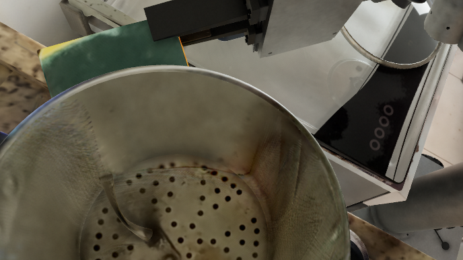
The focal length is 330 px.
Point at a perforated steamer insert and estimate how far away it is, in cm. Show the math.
Pixel: (152, 246)
Edges: (80, 247), (268, 247)
Apparent size = 268 - 80 = 188 px
Actual size ≈ 13.2 cm
Distance = focal length · actual size / apparent size = 330 · 13.2 / 188 = 23.2 cm
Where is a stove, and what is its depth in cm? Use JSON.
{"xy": [351, 179], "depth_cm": 50.8}
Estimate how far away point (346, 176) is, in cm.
50.6
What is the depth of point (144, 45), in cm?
25.5
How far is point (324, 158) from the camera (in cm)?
18.1
